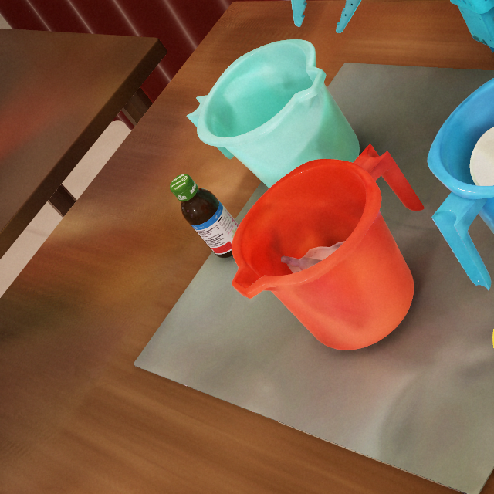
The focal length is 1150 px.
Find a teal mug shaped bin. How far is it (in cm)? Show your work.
Position in the image: (289, 109)
Opposite edges: (216, 147), (330, 93)
Size in the image = √((330 - 216)² + (147 - 93)²) = 126 px
True size ≈ 11.7 cm
Distance from the camera = focal length × true size / size in the image = 1150 × 11.7 / 126 = 106.8 cm
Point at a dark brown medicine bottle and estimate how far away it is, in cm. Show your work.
Position in the image: (211, 215)
Opposite edges: (198, 235), (227, 211)
Size in the image = √((227 - 198)² + (235 - 211)²) = 38 px
True size ≈ 3.6 cm
Distance from the camera = focal length × true size / size in the image = 1150 × 3.6 / 38 = 108.9 cm
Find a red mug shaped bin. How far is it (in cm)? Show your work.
Position in the image: (330, 196)
Opposite edges: (294, 315), (391, 156)
Size in the image = √((391 - 294)² + (315 - 156)²) = 186 px
True size ≈ 14.8 cm
Distance from the camera = focal length × true size / size in the image = 1150 × 14.8 / 186 = 91.5 cm
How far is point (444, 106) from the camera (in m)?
1.08
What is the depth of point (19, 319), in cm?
123.4
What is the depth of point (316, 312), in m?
0.90
